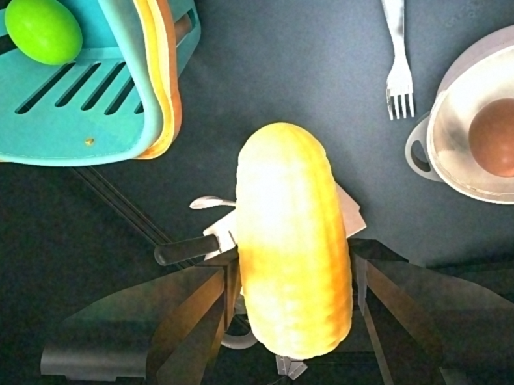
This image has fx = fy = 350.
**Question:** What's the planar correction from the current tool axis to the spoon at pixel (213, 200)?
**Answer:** Aligning the claw with the spoon at pixel (213, 200) in the gripper frame takes 3.1 inches left and 1.9 inches down.

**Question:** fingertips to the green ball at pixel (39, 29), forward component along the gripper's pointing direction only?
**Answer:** About 7.5 inches along the axis.

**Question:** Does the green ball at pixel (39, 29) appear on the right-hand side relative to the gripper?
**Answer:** No

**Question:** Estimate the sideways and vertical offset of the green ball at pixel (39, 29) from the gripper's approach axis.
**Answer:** Move the gripper 8.2 inches left and 3.7 inches up.

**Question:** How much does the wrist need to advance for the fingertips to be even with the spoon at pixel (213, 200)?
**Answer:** 6.8 inches forward.

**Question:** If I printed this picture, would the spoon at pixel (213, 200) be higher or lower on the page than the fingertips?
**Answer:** The spoon at pixel (213, 200) is higher in the picture.

